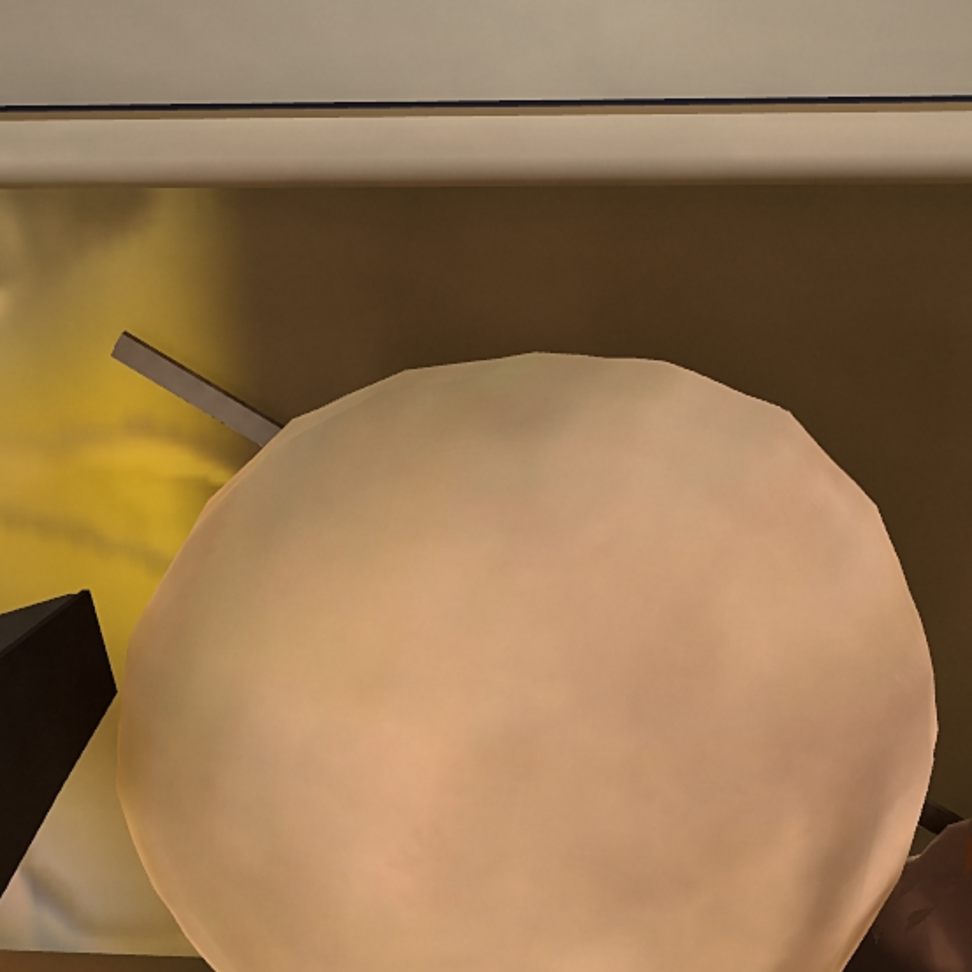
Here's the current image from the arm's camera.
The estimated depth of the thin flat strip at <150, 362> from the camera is 14.8 centimetres.
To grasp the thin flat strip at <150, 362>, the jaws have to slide left.
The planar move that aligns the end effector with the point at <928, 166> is 3.3 centimetres to the right and 4.3 centimetres up.
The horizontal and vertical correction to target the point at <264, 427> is 3.6 centimetres to the left and 0.7 centimetres up.
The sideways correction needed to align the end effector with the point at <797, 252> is 2.5 centimetres to the right.
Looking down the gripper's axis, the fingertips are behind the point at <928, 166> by 2.1 centimetres.
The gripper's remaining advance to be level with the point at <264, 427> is 3.9 centimetres.
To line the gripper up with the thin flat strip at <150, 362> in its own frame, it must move 1.4 centimetres up.
